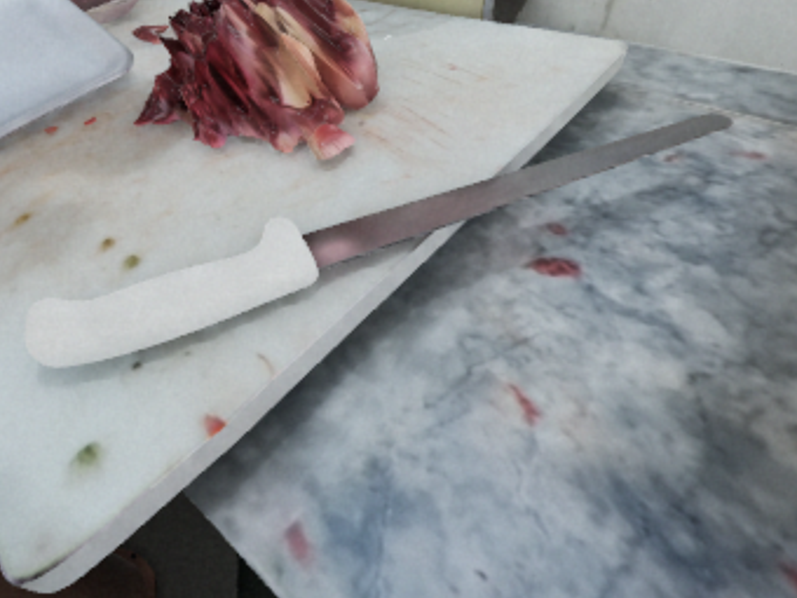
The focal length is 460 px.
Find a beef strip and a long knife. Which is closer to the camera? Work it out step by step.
Beef strip: pixel (244, 36), depth ≈ 32.8 cm
Long knife: pixel (186, 296), depth ≈ 21.1 cm
Comparison: 21.1 < 32.8
Answer: long knife
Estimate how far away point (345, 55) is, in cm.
34.3
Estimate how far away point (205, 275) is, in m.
0.22
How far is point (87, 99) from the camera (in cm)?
43.3
